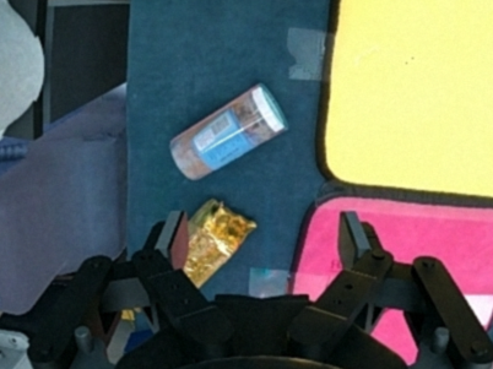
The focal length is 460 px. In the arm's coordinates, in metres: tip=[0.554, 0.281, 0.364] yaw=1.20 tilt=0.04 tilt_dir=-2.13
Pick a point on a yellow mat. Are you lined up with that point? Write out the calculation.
Yellow mat: pixel (434, 26)
Spot straight below the gripper: (276, 101)
Offset right in the image ≈ 0.166 m
Offset up in the image ≈ 0.087 m
Image right, in the arm's axes = (cos(yaw), sin(yaw)) = (cos(1.20), sin(1.20)) = (0.362, 0.932)
Image up, in the arm's axes = (-sin(yaw), cos(yaw)) = (-0.932, 0.362)
Move = offset right × image right + offset up × image up = 0.166 × (0.362, 0.932) + 0.087 × (-0.932, 0.362) = (-0.021, 0.186) m
Goal = tip + move = (0.554, 0.281) + (-0.021, 0.186) = (0.533, 0.467) m
Length of the move = √((-0.021)² + 0.186²) = 0.187 m
Lined up (within 0.02 m)? 0.187 ≥ 0.02, so no
